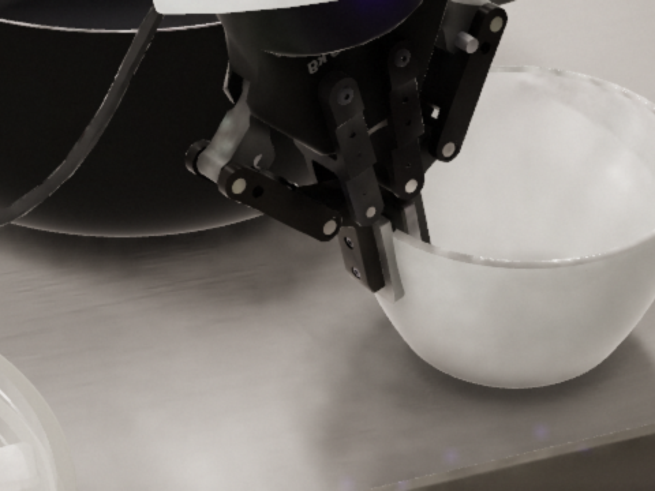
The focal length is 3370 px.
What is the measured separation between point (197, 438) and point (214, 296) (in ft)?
0.284

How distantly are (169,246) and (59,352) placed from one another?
0.260 feet

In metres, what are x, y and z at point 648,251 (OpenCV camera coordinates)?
(0.113, 0.002, 1.179)

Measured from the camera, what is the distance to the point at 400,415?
121.5 centimetres

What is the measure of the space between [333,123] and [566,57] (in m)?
0.308

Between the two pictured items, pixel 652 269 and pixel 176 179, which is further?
pixel 176 179

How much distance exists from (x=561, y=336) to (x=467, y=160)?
0.112m

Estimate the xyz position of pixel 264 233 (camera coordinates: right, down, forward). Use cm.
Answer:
(-2.5, -0.5, 130.7)

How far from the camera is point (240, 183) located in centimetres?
112.0

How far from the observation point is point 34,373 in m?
1.231

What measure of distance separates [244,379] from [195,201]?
0.083 metres

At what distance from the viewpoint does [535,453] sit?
1.142m

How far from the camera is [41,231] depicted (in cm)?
130.6

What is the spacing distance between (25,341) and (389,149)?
0.173 meters

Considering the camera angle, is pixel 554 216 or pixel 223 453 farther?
pixel 554 216

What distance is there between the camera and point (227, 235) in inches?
51.42

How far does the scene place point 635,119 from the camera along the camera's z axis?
4.109 feet

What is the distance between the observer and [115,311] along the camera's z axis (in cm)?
126.3

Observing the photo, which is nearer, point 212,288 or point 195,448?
point 195,448

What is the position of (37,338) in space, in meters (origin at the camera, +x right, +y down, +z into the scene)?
(-0.107, 0.035, 1.248)

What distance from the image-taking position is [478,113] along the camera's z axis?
1.272m
